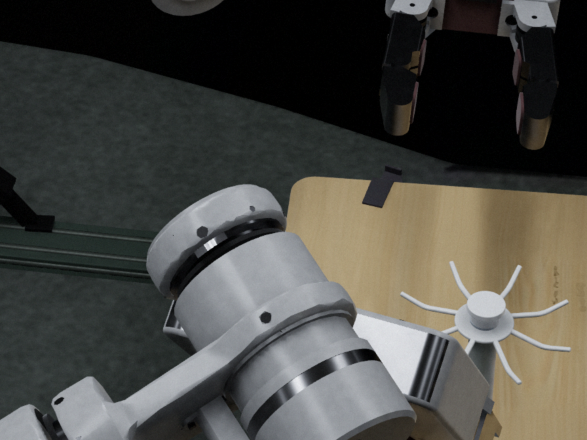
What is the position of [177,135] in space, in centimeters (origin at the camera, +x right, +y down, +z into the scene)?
(-16.9, -12.3, 323.4)

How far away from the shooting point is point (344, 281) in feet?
6.871

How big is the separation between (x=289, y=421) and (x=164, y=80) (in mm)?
2426

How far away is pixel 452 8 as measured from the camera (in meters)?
1.981

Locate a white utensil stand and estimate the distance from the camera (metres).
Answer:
(486, 349), 1.465 metres

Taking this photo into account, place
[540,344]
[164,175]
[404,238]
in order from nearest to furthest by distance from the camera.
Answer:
1. [540,344]
2. [404,238]
3. [164,175]

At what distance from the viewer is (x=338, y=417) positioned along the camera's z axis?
0.925 meters

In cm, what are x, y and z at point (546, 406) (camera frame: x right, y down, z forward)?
(22.3, 16.6, 197.4)

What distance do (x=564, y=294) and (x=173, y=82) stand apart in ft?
4.416

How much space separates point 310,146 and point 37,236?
436 millimetres

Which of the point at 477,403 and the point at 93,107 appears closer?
the point at 477,403

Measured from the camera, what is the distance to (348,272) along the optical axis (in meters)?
2.104

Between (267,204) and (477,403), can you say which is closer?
(267,204)

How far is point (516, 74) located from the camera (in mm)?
1922

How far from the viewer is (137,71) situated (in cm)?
334.8

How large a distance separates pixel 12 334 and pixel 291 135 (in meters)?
0.556

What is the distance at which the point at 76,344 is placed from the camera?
9.541 ft

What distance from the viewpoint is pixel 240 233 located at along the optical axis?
3.193 feet
